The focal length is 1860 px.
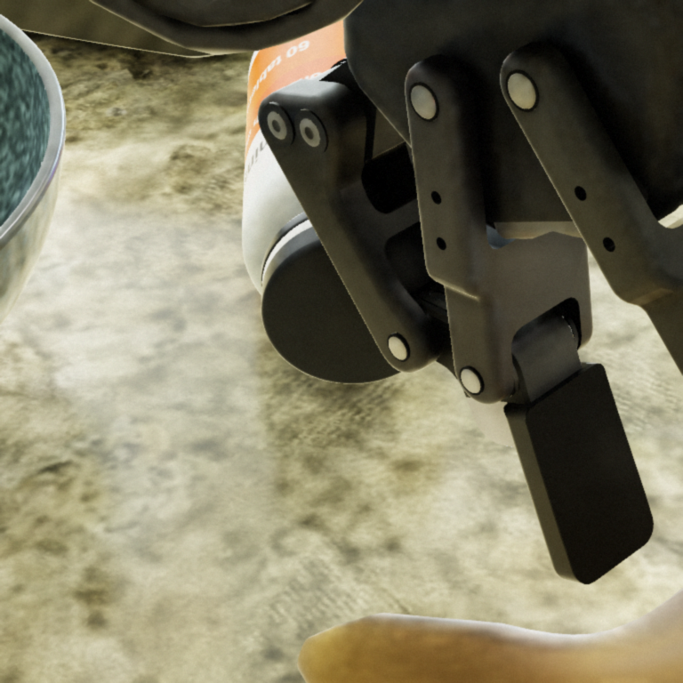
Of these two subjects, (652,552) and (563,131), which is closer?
(563,131)

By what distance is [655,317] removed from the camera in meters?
0.29

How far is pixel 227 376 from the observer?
429 mm

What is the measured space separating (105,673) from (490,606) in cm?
7.7

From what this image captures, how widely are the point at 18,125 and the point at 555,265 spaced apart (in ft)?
0.53

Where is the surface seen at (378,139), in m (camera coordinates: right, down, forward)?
(0.007, -0.038, 0.345)

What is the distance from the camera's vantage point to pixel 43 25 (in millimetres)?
553

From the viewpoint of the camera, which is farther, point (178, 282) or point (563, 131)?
point (178, 282)

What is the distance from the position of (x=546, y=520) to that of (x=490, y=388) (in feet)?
0.10

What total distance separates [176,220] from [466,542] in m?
0.14

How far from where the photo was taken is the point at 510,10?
29.0 centimetres

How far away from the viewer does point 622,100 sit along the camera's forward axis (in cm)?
28.1

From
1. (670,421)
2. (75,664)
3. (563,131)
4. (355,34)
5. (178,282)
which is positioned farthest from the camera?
(178,282)

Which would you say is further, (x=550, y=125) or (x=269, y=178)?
(x=269, y=178)

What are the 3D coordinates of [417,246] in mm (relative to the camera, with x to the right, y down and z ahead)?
(15, -18, 362)

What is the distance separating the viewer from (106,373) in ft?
1.41

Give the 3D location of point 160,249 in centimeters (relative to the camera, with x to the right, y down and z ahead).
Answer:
(-4.6, -2.3, 47.1)

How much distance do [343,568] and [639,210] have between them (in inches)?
4.87

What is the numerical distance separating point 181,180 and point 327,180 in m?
0.16

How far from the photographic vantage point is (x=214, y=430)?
0.41 meters

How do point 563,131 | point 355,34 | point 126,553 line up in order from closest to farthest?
point 563,131, point 355,34, point 126,553

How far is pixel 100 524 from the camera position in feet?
1.28

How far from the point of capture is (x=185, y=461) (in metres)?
0.41
